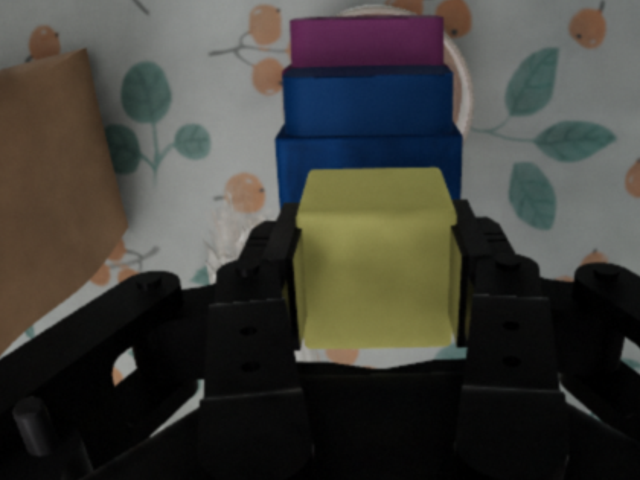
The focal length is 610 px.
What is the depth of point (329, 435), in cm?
7.1
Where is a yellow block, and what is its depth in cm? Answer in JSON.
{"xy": [374, 288], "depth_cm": 14.0}
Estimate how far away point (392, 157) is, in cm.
20.0
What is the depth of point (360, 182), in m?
0.154
